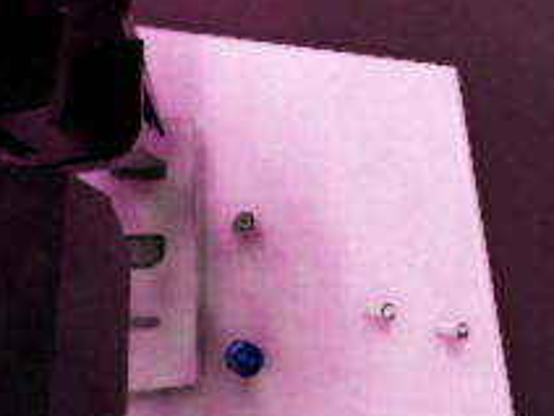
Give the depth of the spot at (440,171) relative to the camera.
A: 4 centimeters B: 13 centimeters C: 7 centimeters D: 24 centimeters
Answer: D
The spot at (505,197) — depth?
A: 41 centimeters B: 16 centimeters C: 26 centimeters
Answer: C
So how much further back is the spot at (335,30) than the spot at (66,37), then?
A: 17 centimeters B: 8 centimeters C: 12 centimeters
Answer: A
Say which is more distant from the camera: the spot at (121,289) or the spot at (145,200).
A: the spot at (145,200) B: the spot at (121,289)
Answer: A
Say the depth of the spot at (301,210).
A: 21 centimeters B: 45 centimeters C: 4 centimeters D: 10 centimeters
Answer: A
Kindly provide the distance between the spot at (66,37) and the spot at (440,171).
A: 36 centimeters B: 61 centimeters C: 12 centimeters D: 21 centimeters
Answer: D
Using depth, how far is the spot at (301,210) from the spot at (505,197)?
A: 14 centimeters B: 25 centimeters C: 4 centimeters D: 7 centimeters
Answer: A
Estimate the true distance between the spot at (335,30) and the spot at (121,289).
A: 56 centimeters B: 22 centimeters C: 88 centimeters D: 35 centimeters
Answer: B
